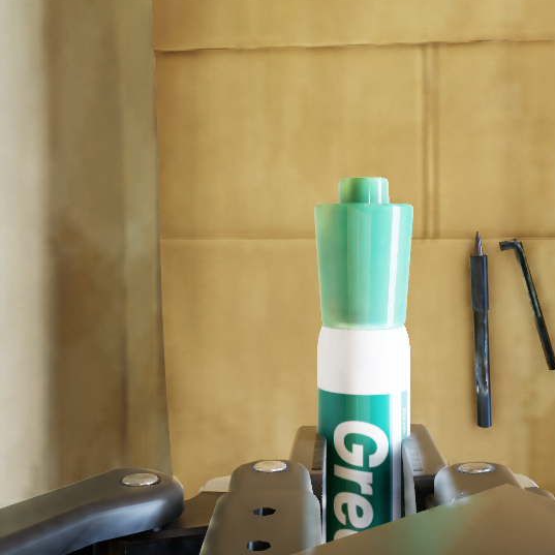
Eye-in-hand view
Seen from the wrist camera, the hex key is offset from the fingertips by 92 mm to the right.
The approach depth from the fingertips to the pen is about 280 mm.
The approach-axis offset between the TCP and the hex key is 280 mm.
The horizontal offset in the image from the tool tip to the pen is 79 mm to the right.
